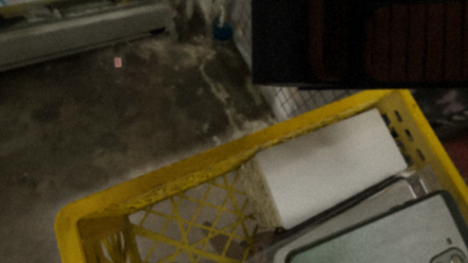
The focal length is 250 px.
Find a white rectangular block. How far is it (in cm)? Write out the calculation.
Position in the image: (353, 164)
Edge pixels: (312, 132), (346, 199)
Apparent span = √((346 − 312)² + (199 − 132)²) = 75 px
True span ≈ 7.4 cm
Distance = focal length × true span ÷ apparent span = 250 × 7.4 ÷ 75 = 24.7 cm
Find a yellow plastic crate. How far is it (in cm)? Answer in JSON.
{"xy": [73, 232], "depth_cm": 16.3}
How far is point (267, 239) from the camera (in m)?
0.286
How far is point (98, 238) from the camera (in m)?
0.189
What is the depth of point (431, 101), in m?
0.331
